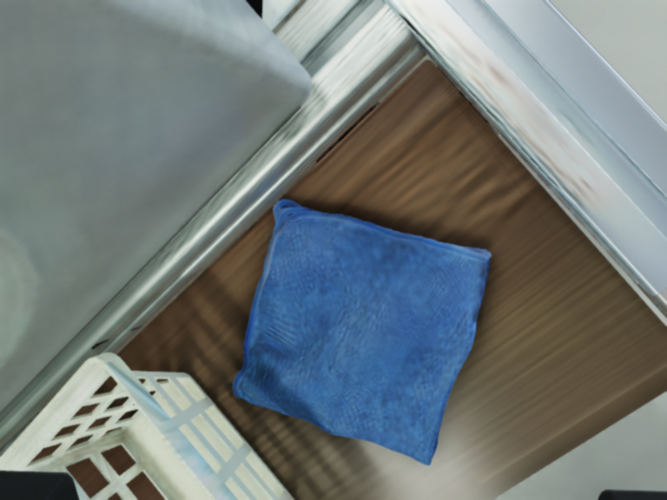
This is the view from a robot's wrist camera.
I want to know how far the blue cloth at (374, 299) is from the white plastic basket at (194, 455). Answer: 0.099 meters
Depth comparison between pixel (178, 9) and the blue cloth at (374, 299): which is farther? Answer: the blue cloth at (374, 299)
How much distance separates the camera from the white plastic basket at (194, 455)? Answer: 0.228 meters
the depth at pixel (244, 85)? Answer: 0.168 meters
